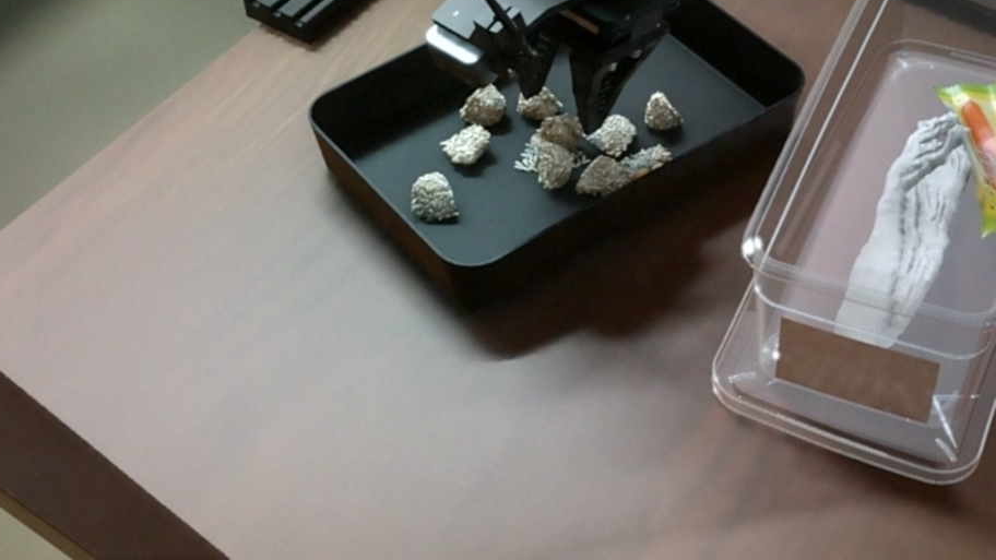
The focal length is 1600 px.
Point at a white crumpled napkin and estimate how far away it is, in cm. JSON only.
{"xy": [923, 202], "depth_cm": 92.8}
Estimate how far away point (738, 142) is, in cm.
96.4
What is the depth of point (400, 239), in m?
0.95
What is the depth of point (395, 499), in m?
0.84
